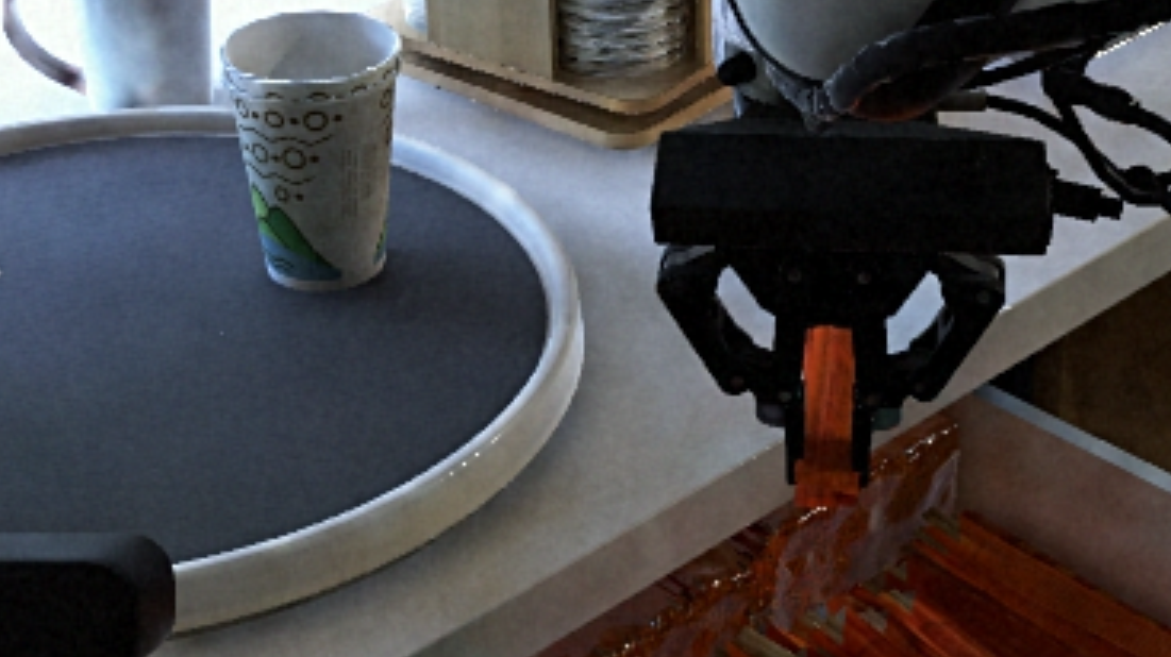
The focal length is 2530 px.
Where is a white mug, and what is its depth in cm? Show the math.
Pixel: (129, 43)
Edges: (0, 13), (210, 5)
Size in pixels = √((210 - 0)² + (13 - 5)²) = 210 px
Actual size ≈ 12.2 cm
Depth = focal length × actual size / size in pixels = 2530 × 12.2 / 210 = 147.0 cm
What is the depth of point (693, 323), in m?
0.965
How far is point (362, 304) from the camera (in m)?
1.260
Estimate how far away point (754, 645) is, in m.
1.266
